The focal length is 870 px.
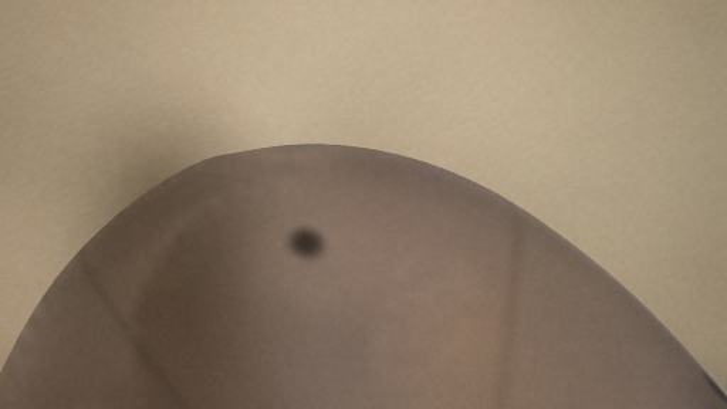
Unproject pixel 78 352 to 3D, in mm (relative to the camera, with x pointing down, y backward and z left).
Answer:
(19, -113, 37)

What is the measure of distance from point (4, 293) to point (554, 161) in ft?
0.50

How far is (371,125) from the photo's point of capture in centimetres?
24.3

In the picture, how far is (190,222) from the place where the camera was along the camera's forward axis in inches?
5.15

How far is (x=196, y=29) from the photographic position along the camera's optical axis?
25.6 cm

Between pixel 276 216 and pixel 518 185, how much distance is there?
120 mm

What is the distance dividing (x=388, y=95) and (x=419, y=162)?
0.10 m

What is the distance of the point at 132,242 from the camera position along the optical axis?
13.0 cm

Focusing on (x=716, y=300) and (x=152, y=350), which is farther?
(x=716, y=300)

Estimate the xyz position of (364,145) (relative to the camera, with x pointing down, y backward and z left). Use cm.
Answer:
(-1.6, -24.1, 0.0)

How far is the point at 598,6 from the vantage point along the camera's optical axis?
256 millimetres

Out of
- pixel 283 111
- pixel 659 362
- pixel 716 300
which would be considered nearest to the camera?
pixel 659 362

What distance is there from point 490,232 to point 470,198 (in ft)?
0.04

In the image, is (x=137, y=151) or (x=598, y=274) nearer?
(x=598, y=274)

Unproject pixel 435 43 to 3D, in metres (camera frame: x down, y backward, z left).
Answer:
(-0.047, -0.253, -0.021)

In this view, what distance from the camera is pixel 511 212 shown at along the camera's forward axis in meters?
0.13

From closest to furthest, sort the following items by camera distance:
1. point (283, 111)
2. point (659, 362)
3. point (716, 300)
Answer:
1. point (659, 362)
2. point (716, 300)
3. point (283, 111)

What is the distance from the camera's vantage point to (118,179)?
23.9 cm

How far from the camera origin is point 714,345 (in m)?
0.22

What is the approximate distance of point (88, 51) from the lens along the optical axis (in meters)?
0.25

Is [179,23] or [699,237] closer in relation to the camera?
[699,237]
